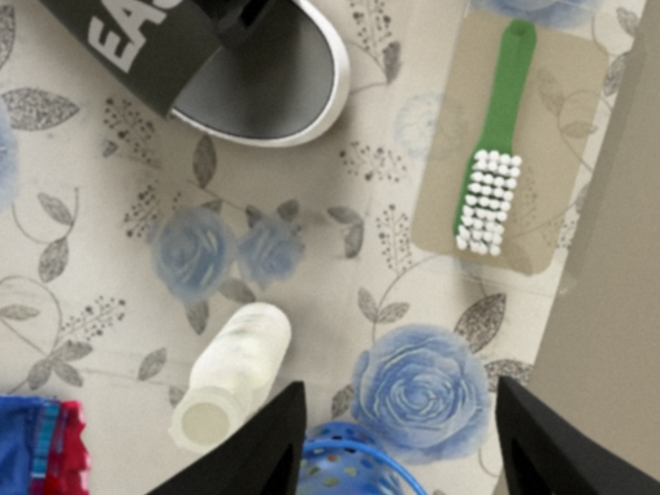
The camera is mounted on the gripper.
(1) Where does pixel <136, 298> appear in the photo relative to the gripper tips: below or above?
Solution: In the photo, pixel <136, 298> is above the gripper tips.
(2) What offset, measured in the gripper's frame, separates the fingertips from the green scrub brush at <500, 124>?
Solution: 2.6 inches right, 2.0 inches up and 7.2 inches forward.
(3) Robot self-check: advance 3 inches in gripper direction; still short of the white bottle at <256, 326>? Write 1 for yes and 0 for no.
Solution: 1
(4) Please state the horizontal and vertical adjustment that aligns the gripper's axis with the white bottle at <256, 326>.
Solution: The alignment correction needed for the white bottle at <256, 326> in gripper coordinates is 3.3 inches left and 2.4 inches down.
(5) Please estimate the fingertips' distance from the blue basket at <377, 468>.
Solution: roughly 7.0 inches
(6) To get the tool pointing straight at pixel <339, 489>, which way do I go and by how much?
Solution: Move 1.2 inches left and 4.9 inches down to align with pixel <339, 489>.
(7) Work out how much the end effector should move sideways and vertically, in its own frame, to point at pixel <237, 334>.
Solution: The sideways and vertical offset from the gripper's axis to pixel <237, 334> is 3.6 inches left and 2.3 inches down.
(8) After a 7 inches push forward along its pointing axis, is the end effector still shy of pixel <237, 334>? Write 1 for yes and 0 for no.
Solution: 0
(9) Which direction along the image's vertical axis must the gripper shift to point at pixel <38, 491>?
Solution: Head down to aim at pixel <38, 491>.
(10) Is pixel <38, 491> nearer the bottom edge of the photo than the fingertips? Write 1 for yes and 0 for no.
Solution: 1.
